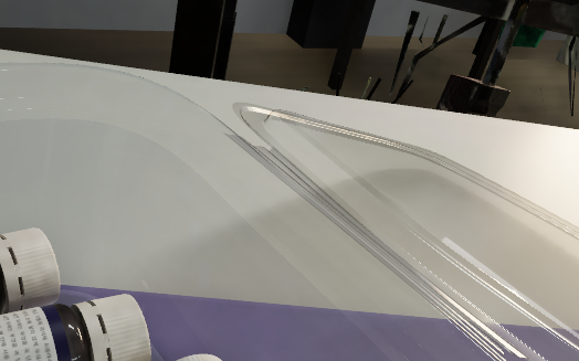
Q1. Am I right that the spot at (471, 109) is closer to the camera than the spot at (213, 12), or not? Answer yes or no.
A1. yes

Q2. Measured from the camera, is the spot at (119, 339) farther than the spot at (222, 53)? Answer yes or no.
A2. no

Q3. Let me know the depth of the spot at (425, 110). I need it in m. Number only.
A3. 0.363

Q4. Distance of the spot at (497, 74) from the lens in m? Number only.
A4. 0.517

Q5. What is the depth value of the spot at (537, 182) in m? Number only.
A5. 0.316

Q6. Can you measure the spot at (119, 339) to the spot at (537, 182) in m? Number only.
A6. 0.239

